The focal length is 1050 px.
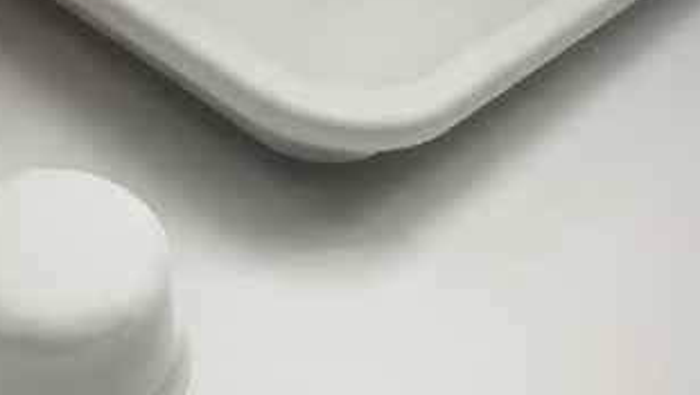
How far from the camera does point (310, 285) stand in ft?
0.738

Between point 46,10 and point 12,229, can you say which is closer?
point 12,229

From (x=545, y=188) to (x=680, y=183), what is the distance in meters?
0.040

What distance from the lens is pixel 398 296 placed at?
0.746 feet

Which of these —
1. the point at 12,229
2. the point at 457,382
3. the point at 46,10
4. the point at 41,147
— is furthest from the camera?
the point at 46,10

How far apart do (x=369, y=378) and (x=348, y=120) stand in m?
0.053

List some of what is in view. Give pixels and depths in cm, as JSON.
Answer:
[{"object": "small white bottle", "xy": [86, 382], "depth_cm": 11.7}]

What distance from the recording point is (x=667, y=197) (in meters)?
0.273

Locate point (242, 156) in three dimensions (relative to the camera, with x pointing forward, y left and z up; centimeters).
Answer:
(25.3, 2.6, 1.0)

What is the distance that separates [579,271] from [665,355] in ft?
0.090

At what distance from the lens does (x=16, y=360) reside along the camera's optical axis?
112 millimetres

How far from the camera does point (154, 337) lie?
12.3 centimetres

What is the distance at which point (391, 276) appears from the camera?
23.2cm

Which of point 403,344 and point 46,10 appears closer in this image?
point 403,344

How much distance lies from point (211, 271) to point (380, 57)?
9.3 centimetres

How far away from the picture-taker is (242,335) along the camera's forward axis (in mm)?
211

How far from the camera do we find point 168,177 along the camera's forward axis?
0.796 feet

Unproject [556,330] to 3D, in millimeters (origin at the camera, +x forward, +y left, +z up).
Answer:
(229, -45, -29)
